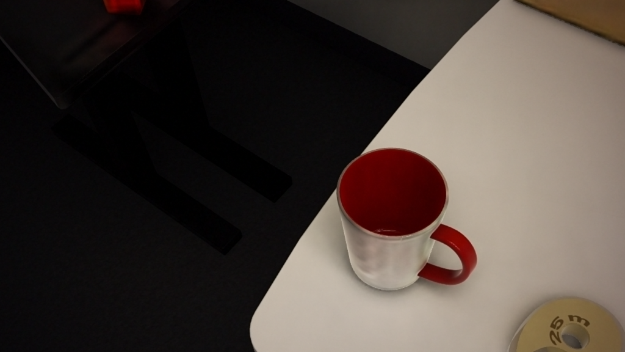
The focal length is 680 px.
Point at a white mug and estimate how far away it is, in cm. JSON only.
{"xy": [390, 195], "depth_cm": 61.2}
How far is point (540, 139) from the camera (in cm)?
70.7
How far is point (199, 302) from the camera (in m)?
1.411
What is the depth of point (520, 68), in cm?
76.8
